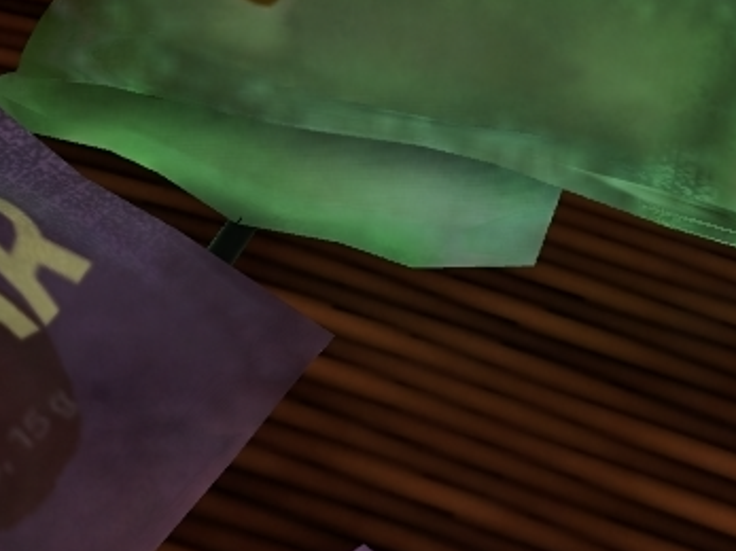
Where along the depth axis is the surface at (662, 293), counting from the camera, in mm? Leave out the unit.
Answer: 204
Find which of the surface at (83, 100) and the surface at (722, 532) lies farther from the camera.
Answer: surface at (83, 100)
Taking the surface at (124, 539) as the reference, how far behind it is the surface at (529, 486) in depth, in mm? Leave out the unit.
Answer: 31
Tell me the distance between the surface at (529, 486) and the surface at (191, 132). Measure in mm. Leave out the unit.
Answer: 53
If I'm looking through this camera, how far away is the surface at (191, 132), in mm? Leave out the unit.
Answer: 206
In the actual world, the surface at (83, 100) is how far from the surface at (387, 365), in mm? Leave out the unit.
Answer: 45
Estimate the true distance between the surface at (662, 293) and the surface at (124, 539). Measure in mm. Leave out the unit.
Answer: 76
